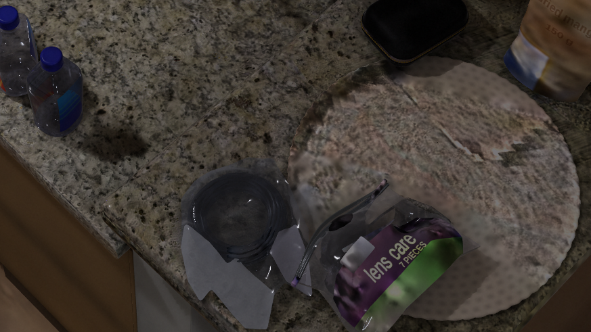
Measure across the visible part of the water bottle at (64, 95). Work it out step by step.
True span ≈ 7.4 cm
Edges: (30, 102), (83, 92)
Apparent span = √((83 − 30)² + (102 − 92)²) = 54 px
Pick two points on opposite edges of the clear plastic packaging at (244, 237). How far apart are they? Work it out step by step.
True span ≈ 22.9 cm
Edges: (244, 158), (244, 327)
Apparent span = 327 − 158 = 169 px
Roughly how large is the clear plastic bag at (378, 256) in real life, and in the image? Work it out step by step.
True span ≈ 15.2 cm
Edges: (336, 212), (417, 298)
Apparent span = √((417 − 336)² + (298 − 212)²) = 118 px
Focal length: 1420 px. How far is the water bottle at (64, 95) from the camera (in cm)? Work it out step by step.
Depth = focal length × true span ÷ apparent span = 1420 × 7.4 ÷ 54 = 194.6 cm
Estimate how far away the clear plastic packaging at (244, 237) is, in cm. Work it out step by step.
Depth = focal length × true span ÷ apparent span = 1420 × 22.9 ÷ 169 = 192.4 cm
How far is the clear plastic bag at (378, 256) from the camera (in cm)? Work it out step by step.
Depth = focal length × true span ÷ apparent span = 1420 × 15.2 ÷ 118 = 182.9 cm
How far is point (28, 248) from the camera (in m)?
2.457
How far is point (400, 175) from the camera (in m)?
1.882
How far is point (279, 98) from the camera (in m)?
1.942
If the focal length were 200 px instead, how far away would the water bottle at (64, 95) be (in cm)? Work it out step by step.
Depth = focal length × true span ÷ apparent span = 200 × 7.4 ÷ 54 = 27.4 cm
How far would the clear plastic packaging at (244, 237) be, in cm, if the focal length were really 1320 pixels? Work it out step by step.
Depth = focal length × true span ÷ apparent span = 1320 × 22.9 ÷ 169 = 178.9 cm
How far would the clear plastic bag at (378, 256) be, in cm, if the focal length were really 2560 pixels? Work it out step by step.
Depth = focal length × true span ÷ apparent span = 2560 × 15.2 ÷ 118 = 329.8 cm
